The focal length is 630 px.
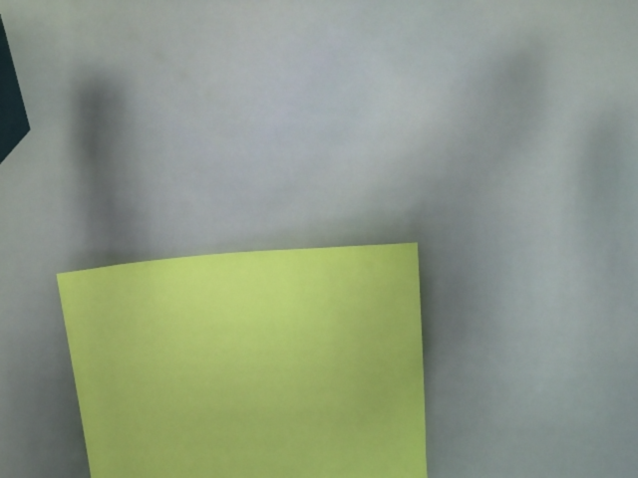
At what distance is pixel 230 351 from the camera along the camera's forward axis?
13.8cm

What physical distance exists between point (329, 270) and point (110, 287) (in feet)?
0.153

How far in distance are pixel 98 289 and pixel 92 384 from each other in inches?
0.85

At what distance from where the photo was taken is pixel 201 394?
140mm

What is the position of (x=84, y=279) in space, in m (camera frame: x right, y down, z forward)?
(-0.049, 0.008, 0.131)

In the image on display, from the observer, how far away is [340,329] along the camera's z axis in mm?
139

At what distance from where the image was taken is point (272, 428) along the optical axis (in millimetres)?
143

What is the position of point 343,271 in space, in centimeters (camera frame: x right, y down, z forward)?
(0.5, 0.7, 13.4)

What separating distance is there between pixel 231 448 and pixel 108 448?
0.027 m

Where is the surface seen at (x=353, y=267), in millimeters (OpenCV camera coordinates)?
(7, 6, 133)

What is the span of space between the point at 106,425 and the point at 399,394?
0.066 m

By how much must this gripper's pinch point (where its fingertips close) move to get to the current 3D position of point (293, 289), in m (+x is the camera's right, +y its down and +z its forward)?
(-0.008, 0.034, 0.043)

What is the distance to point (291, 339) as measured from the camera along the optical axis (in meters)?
0.138

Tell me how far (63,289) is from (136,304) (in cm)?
1.5

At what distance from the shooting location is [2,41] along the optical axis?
89 mm

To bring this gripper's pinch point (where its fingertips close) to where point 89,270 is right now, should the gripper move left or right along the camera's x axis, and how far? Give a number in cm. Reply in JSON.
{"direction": "left", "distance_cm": 5.0}

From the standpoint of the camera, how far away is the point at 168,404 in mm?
140

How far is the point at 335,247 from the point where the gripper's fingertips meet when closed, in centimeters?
4.6

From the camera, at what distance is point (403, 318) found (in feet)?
0.448

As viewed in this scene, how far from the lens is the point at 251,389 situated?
14.0cm
